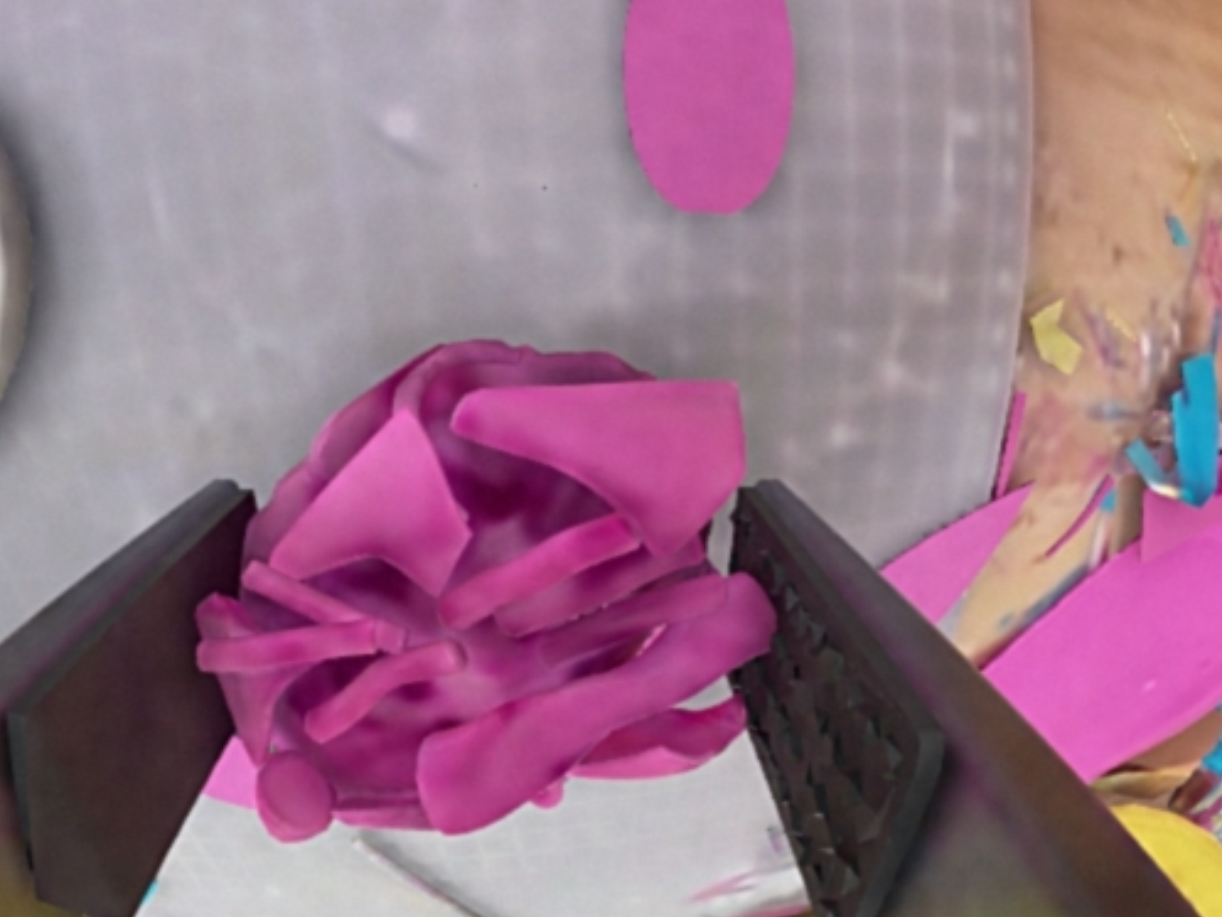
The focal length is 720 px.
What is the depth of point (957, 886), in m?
0.03
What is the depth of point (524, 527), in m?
0.07
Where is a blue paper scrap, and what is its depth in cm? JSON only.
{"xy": [1178, 483], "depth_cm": 12.3}
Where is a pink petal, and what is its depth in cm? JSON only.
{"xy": [731, 82], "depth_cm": 9.2}
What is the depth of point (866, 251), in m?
0.11
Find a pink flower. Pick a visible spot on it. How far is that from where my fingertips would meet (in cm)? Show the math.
Where the fingertips would meet: pixel (492, 577), depth ~ 8.9 cm
Pink flower: pixel (377, 669), depth ~ 6.8 cm
Ahead = object depth - fingertip depth = 6.8 - 8.9 = -2.1 cm
Right of the fingertips ~ -1.0 cm
Down from the fingertips ~ 0.7 cm
Straight-line distance = sqrt(ahead**2 + right**2 + down**2) = sqrt((-2.1)**2 + (-1.0)**2 + 0.7**2) = 2.4 cm
